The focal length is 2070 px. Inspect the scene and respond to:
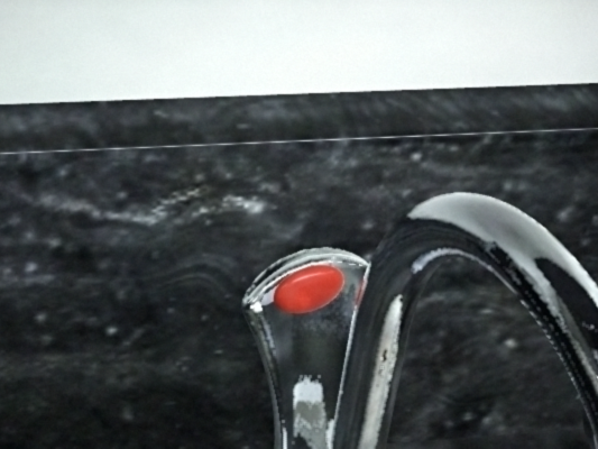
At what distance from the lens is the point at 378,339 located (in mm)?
386

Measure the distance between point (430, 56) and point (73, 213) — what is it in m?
0.086

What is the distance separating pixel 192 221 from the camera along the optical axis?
0.455 metres

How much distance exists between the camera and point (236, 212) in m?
0.456

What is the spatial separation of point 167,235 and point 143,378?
0.148 ft

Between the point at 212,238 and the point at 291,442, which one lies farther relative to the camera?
the point at 212,238

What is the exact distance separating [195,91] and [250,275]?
0.046 metres

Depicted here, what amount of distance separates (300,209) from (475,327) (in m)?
0.063

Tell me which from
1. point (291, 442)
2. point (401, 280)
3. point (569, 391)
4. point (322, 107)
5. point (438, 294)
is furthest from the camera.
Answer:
point (569, 391)

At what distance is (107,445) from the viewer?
49.7 cm

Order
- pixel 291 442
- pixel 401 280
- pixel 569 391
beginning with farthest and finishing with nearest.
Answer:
pixel 569 391, pixel 291 442, pixel 401 280

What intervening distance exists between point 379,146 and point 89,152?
0.064 metres

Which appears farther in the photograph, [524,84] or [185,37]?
[524,84]

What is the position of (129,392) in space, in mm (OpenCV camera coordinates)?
(-40, 40, 487)

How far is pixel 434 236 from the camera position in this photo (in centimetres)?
35.1

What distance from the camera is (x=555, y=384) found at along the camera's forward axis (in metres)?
0.517

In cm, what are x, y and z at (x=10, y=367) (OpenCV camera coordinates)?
(-6.6, 3.3, 47.3)

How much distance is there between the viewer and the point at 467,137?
1.493ft

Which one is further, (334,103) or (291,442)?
(334,103)

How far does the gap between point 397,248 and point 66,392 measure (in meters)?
0.142

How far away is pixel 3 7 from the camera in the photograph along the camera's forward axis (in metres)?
0.426

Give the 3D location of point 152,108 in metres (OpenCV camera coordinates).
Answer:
(-0.032, -0.025, 0.448)

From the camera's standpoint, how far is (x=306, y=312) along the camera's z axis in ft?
1.366
